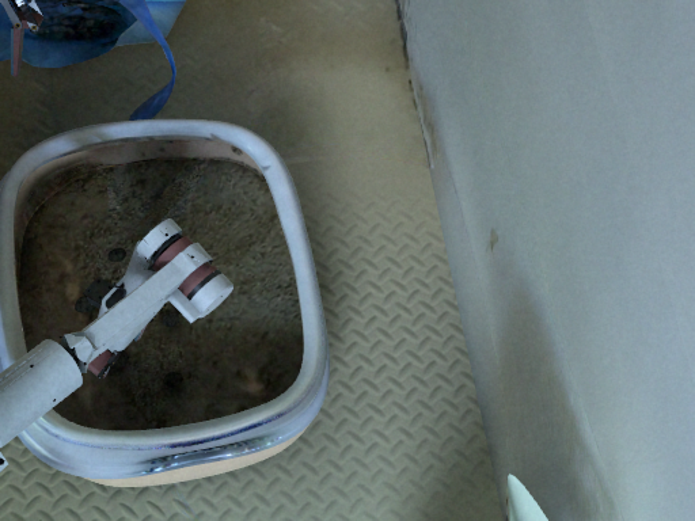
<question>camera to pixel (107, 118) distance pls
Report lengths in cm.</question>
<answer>201 cm.</answer>
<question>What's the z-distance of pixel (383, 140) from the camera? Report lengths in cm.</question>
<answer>203 cm.</answer>
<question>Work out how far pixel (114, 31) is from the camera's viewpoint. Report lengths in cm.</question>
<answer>207 cm.</answer>
